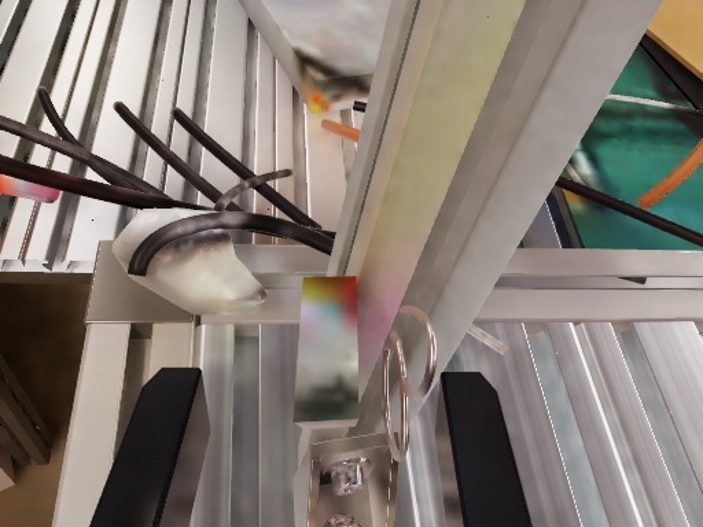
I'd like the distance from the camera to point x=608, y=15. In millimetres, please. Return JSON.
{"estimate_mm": 84}
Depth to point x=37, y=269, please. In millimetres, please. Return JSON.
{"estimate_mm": 308}
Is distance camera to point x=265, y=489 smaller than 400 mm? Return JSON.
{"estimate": true}
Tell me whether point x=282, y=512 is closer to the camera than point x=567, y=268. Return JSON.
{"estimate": true}
